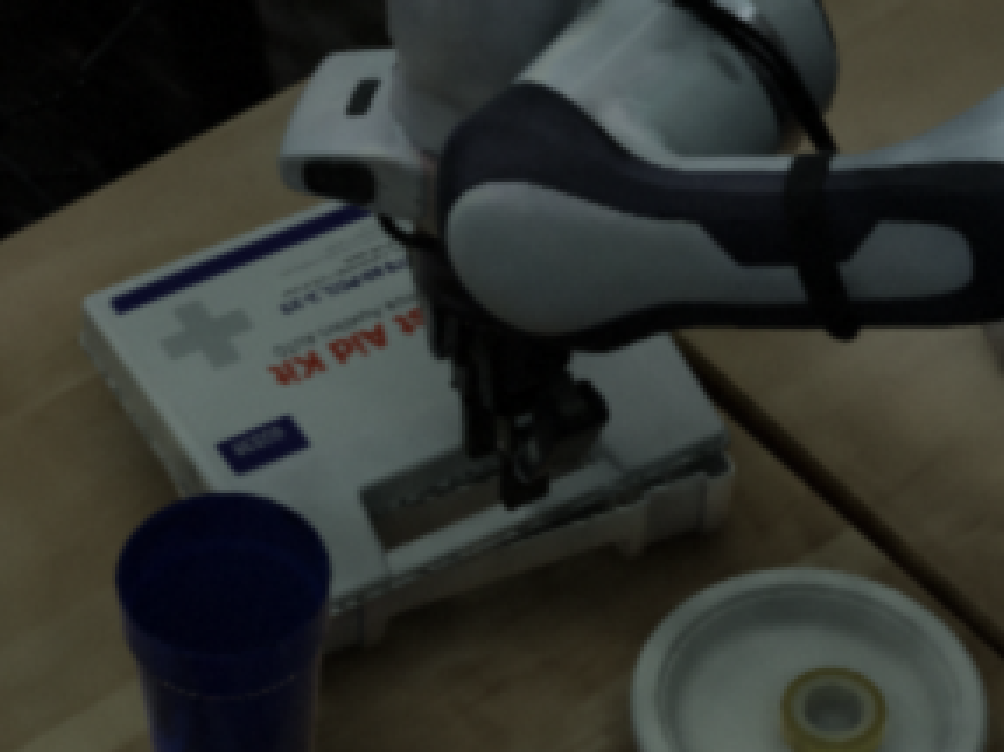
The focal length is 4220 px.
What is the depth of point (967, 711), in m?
1.82
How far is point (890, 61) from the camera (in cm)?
211.6
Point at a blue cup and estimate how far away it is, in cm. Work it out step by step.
Pixel: (243, 676)
Opposite edges: (136, 671), (317, 671)
Span in the image = 317 - 136 = 181 px
Actual span ≈ 7.4 cm
Distance = focal length × actual span / span in the image = 4220 × 7.4 / 181 = 172.5 cm
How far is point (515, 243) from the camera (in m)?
1.52
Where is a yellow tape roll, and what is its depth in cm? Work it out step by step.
Pixel: (809, 690)
Opposite edges: (780, 717), (884, 717)
Span in the image = 884 - 780 = 104 px
Actual span ≈ 4.5 cm
Distance = focal length × actual span / span in the image = 4220 × 4.5 / 104 = 182.6 cm
